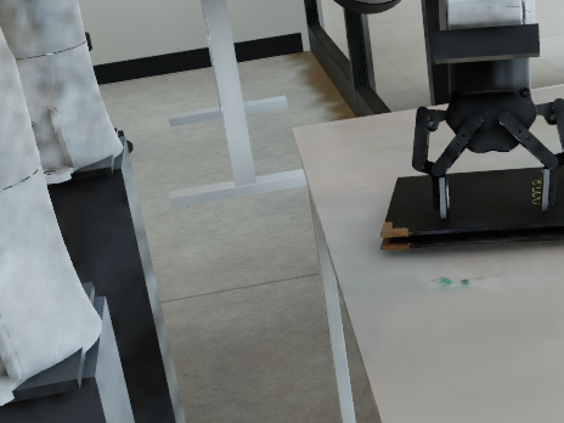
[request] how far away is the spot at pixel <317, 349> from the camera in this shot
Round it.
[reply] 2.3 metres
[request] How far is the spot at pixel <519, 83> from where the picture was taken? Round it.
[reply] 0.9 metres
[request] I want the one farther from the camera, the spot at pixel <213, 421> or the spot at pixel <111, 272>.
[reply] The spot at pixel <213, 421>
